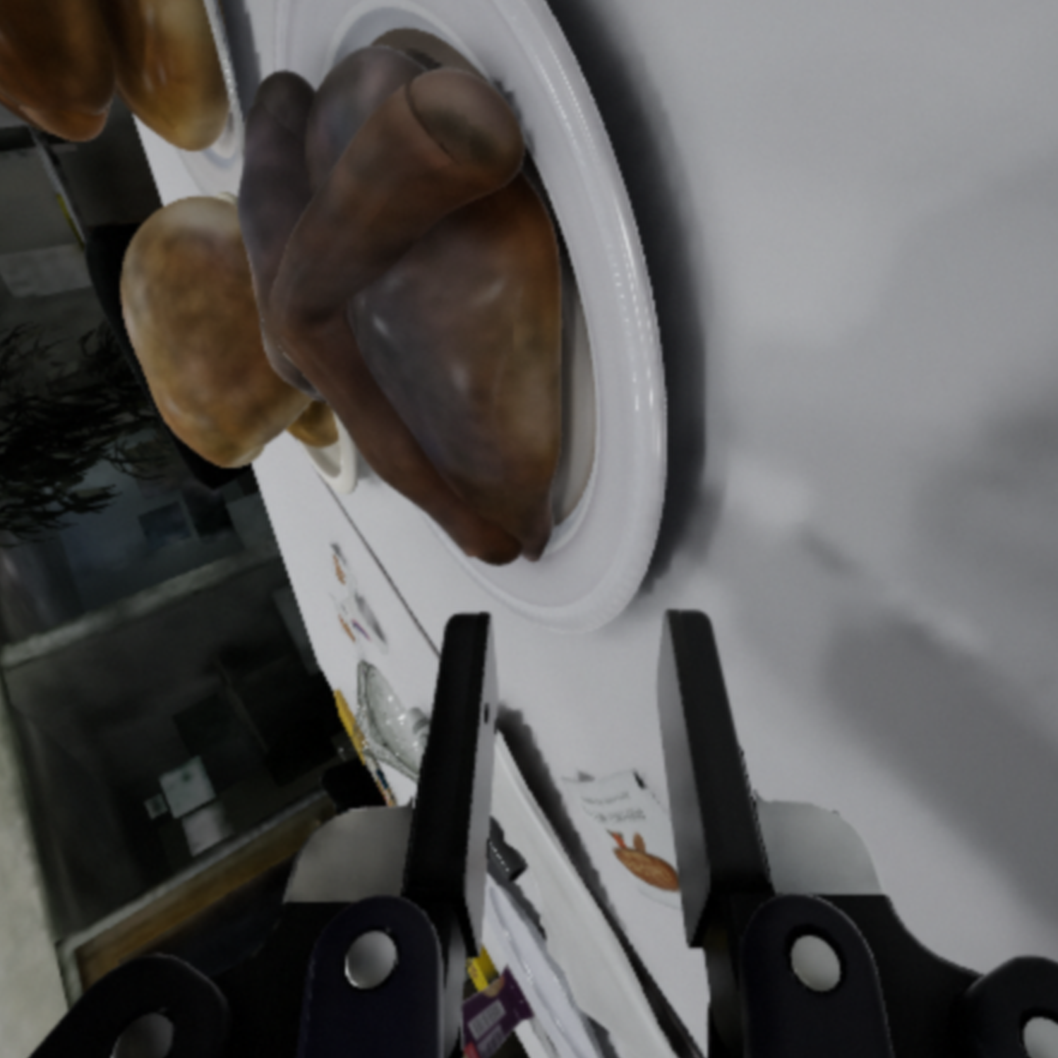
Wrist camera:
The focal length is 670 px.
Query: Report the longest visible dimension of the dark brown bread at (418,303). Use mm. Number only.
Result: 119
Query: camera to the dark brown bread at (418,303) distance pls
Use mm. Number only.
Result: 143
